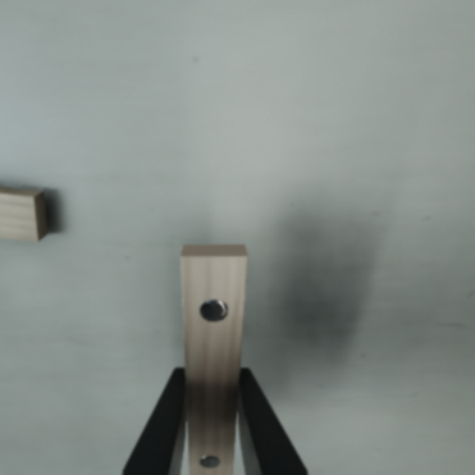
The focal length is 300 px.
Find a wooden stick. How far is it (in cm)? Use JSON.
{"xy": [219, 314], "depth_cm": 8.5}
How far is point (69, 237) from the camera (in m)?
0.120
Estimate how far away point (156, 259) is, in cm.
12.5
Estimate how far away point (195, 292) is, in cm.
8.2
